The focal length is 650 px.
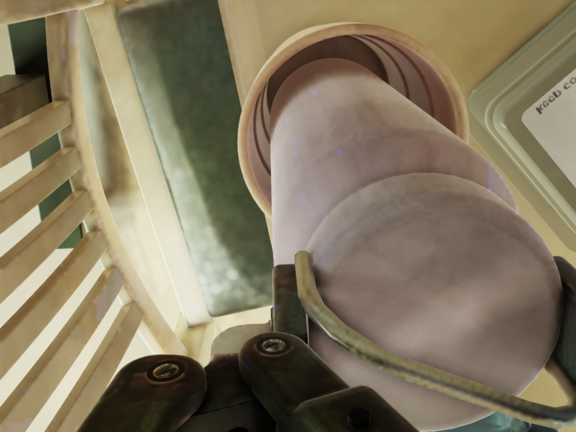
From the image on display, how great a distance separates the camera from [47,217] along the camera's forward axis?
59.3 centimetres

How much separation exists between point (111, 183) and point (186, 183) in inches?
19.37

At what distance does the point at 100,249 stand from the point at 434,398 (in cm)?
55.8

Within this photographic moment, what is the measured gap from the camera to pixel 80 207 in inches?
24.95

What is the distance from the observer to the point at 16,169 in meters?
1.18

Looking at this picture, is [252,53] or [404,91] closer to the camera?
[404,91]

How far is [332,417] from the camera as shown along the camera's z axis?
0.292 feet

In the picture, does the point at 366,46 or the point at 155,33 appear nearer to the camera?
the point at 366,46

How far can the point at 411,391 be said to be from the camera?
0.15 m

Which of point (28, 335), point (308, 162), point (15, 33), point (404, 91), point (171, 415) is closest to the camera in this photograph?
point (171, 415)

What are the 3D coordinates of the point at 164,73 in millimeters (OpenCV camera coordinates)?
(-134, -155, 707)

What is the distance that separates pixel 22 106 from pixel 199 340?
1.466 feet

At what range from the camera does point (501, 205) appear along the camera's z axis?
13.8cm

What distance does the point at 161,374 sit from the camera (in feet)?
0.35

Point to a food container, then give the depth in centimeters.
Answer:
(572, 8), 36.1 centimeters

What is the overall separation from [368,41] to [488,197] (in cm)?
24.3

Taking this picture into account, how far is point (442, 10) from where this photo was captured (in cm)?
40.2

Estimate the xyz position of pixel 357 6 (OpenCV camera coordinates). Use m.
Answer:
(0.042, -0.129, 0.400)
